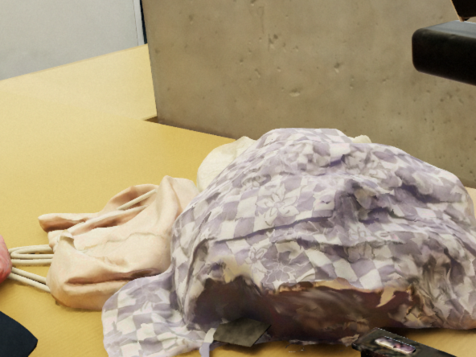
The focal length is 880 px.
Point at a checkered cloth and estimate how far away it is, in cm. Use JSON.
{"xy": [324, 227], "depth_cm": 59.9}
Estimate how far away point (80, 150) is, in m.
1.139
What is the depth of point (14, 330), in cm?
48.7
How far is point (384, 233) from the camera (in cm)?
60.8
